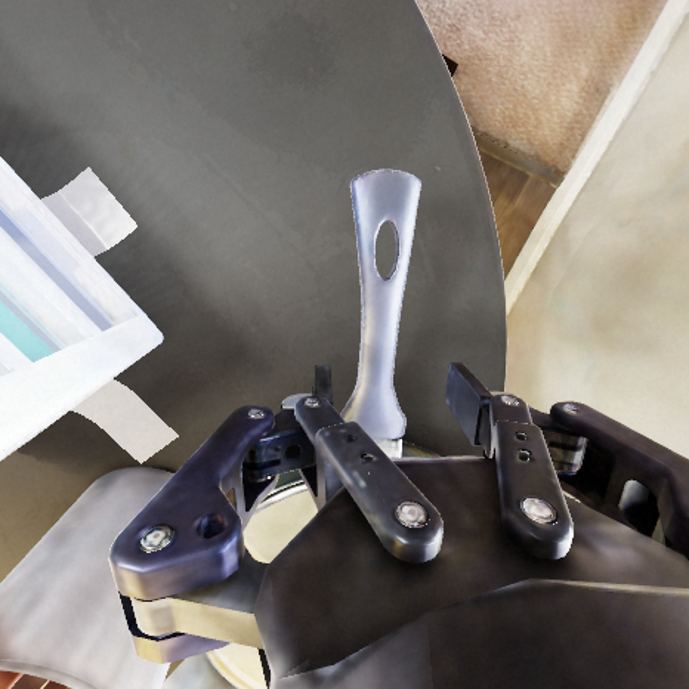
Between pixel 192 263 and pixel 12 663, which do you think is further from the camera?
pixel 192 263

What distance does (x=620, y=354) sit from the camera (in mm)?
613

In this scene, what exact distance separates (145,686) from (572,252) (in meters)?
1.00

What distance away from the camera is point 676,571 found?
6.4cm

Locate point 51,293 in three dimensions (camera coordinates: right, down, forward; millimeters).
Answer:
(-179, -31, 210)

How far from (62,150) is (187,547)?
0.961ft

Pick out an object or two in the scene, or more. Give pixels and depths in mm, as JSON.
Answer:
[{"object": "frying pan", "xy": [401, 201], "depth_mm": 163}]

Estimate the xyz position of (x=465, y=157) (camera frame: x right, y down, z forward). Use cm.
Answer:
(8.6, -13.4, 24.6)

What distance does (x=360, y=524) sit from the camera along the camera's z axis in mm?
73

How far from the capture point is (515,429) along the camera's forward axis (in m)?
0.10

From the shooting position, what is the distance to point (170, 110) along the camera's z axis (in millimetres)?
231

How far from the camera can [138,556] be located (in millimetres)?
63

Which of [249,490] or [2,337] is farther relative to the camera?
[2,337]

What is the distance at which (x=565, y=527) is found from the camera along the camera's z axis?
0.212ft

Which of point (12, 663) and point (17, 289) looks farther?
point (17, 289)

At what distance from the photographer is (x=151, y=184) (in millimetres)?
244

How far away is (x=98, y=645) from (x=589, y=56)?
4.398ft

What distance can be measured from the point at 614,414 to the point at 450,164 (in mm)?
561
